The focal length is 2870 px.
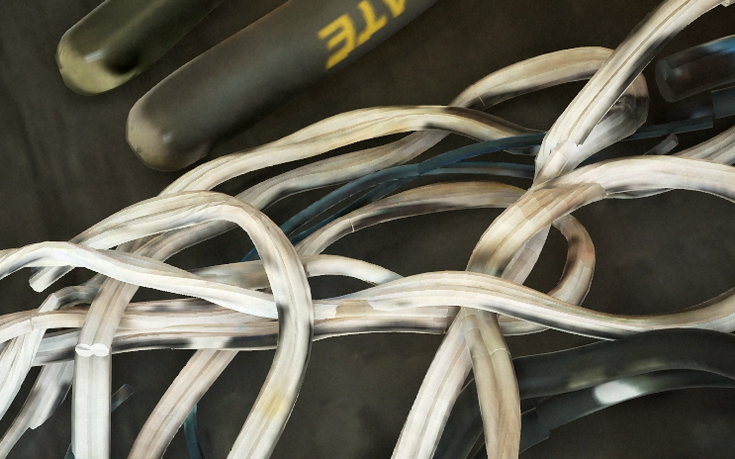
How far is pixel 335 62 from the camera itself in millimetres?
654

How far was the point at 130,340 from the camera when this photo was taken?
607mm

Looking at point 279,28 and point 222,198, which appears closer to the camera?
point 222,198

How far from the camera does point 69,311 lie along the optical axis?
0.606m

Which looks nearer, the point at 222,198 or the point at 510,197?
the point at 222,198

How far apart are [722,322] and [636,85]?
0.286 ft

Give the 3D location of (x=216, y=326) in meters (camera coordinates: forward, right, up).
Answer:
(0.601, -0.032, -0.020)

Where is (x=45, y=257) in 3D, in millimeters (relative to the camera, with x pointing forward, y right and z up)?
(592, -66, -6)

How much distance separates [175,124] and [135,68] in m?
0.036

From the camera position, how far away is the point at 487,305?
0.549 metres

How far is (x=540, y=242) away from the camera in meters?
0.584

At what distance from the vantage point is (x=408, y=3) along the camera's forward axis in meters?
0.656

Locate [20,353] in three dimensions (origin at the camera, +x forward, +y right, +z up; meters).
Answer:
(0.608, -0.073, -0.026)

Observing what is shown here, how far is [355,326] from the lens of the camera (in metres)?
0.568

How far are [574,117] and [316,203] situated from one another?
6.4 cm

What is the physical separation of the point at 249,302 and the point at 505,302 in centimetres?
6.0

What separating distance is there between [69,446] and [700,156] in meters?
0.146

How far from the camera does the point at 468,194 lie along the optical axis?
621 mm

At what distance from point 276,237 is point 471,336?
0.046 meters

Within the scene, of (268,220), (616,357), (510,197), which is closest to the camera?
(616,357)

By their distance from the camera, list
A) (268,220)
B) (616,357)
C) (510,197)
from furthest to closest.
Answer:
(510,197) > (268,220) > (616,357)

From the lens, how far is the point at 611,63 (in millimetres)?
577

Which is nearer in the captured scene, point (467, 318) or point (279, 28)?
point (467, 318)
